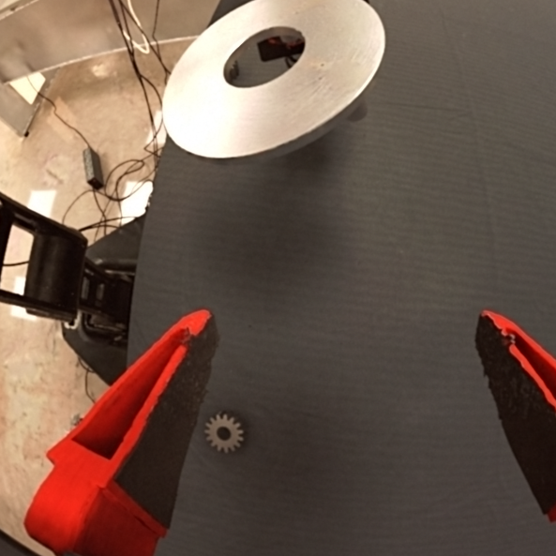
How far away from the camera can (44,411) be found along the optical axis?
4.380ft

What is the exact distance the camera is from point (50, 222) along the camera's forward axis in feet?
1.807

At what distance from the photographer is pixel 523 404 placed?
0.061 metres

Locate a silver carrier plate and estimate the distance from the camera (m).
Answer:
[338, 43], 0.147 m

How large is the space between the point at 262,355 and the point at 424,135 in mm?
347

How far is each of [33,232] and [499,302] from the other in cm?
78.8

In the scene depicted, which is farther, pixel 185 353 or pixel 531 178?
pixel 531 178

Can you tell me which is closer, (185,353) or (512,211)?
(185,353)

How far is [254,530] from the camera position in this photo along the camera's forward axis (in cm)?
33.3

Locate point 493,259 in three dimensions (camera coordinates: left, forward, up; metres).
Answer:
(-0.257, 0.357, 0.018)

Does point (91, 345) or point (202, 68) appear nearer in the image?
point (202, 68)

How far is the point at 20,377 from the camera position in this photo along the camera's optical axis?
4.551 ft

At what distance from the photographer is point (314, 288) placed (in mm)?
381

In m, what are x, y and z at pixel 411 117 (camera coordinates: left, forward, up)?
(-0.177, 0.411, 0.220)

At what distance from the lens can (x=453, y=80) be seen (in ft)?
1.369

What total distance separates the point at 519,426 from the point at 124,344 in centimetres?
110.7

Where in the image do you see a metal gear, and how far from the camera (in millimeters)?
[228,444], 334 millimeters

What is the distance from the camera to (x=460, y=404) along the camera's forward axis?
0.330 metres

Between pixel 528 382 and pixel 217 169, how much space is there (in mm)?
426
